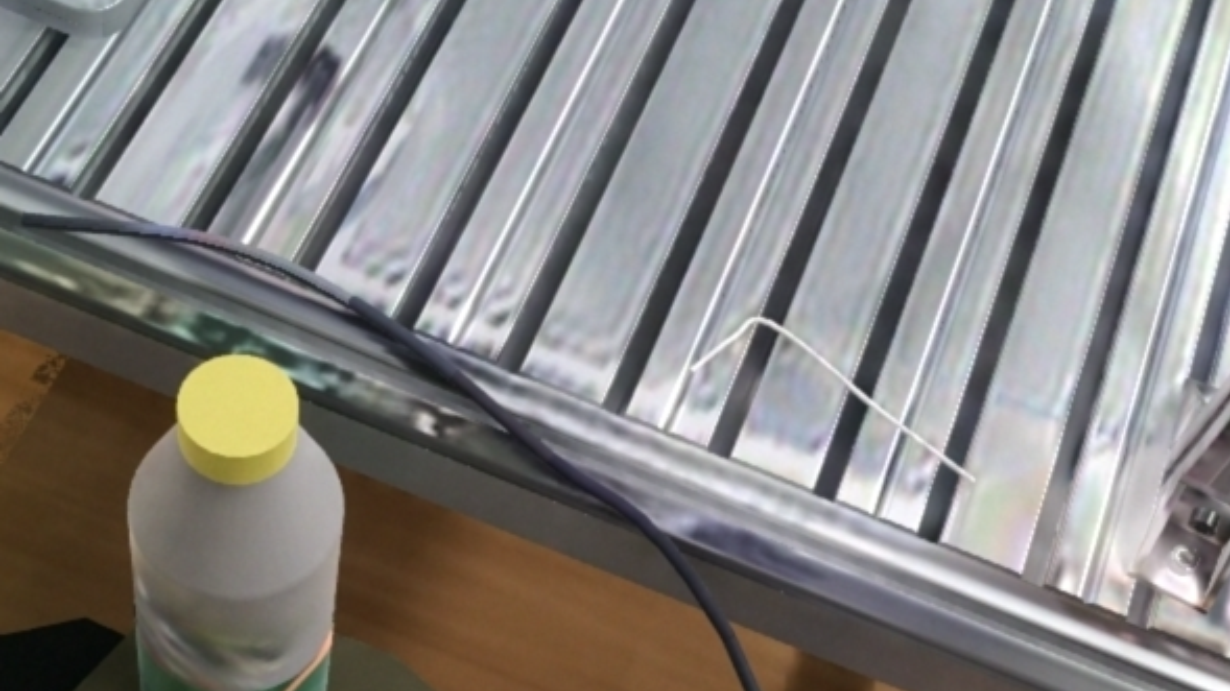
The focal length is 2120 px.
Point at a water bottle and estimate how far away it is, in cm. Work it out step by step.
Location: (251, 485)
Edge pixels: (132, 562), (337, 562)
Span in pixels = 337 - 132 = 205 px
Physical span ≈ 5.9 cm
Depth = focal length · physical span / span in pixels = 2120 · 5.9 / 205 = 61.0 cm
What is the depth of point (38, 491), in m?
1.476
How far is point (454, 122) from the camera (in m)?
0.790
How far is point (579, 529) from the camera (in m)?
0.739
